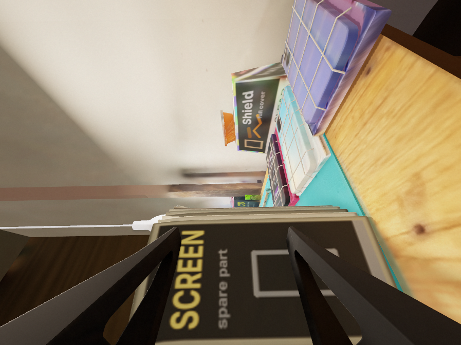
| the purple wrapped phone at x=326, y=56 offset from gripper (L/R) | Right by 8 cm. |
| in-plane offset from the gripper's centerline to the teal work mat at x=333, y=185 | Right by 10 cm and up by 1 cm. |
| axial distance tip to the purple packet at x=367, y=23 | 6 cm. |
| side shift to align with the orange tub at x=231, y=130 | Left by 1 cm. |
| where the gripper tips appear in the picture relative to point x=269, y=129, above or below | Below. |
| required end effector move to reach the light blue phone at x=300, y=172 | Right by 9 cm, up by 0 cm and forward by 11 cm. |
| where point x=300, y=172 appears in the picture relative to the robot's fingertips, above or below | Above. |
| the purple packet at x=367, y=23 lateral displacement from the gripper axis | Right by 9 cm. |
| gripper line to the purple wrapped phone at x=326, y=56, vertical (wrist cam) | Up by 12 cm. |
